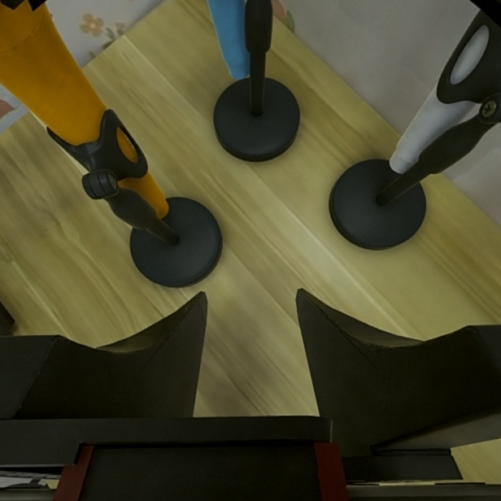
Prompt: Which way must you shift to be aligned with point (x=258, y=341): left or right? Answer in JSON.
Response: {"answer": "right"}

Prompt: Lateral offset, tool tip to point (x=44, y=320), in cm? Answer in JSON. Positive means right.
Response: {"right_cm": -25.2}

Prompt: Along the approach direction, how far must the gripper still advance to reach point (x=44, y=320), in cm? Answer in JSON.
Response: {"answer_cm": 7.7}

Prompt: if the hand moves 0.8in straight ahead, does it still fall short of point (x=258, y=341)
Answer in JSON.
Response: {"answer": true}

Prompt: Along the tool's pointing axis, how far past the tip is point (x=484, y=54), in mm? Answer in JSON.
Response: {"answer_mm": 110}

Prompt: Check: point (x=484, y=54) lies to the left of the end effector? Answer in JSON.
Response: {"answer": false}

